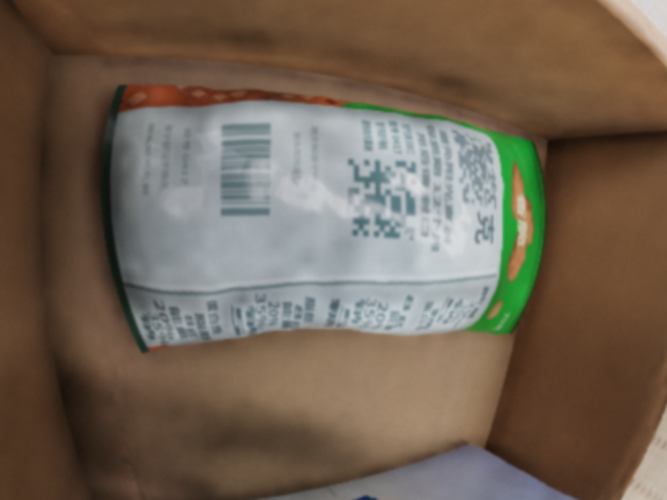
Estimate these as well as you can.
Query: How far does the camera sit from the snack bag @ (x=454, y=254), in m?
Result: 0.135 meters.
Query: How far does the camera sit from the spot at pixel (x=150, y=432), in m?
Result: 0.145 meters.
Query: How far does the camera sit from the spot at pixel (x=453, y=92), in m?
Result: 0.148 meters.
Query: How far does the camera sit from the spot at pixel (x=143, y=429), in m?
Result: 0.144 meters.
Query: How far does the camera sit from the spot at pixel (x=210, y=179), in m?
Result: 0.115 meters.
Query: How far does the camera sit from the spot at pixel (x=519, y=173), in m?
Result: 0.162 meters.
